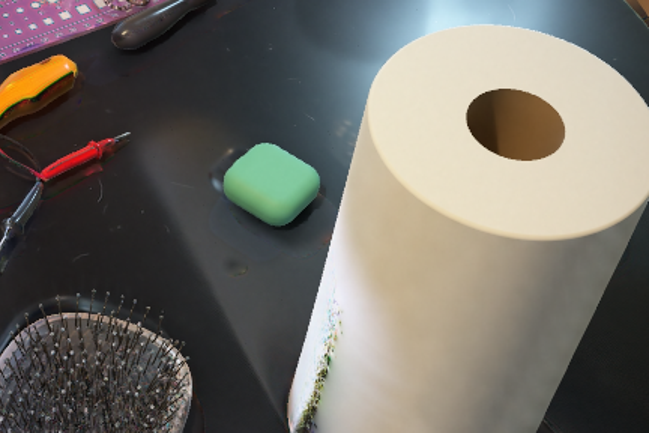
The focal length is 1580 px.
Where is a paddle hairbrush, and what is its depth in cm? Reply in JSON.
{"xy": [104, 384], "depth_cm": 78.1}
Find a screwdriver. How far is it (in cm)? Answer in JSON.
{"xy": [155, 17], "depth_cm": 99.1}
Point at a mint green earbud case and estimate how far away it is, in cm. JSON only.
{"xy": [278, 188], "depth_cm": 90.3}
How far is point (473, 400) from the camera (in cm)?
70.3
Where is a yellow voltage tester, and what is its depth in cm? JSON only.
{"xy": [26, 96], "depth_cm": 93.3}
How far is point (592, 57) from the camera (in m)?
0.691
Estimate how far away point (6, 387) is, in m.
0.798
